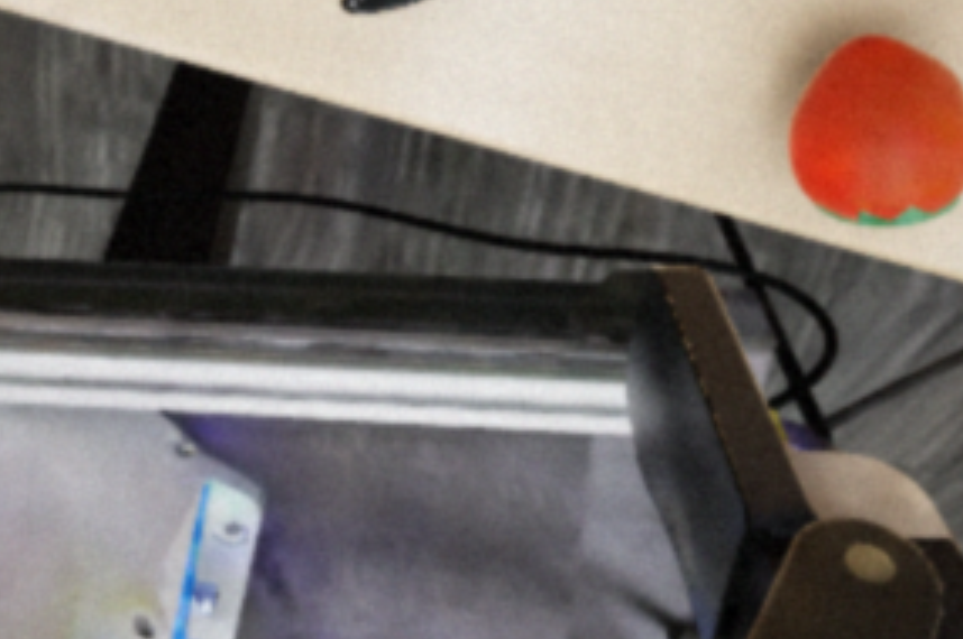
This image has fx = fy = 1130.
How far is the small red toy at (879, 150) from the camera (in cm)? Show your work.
Actual span: about 4.7 cm
Edges: (844, 221), (928, 53)
Span in pixels = sqrt((928 - 844)^2 + (221 - 53)^2) = 188 px
Distance = focal length * actual span / span in pixels = 1130 * 4.7 / 188 = 28.2 cm
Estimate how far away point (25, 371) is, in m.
0.429
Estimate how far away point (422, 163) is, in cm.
143.9
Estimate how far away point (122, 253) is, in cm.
68.7
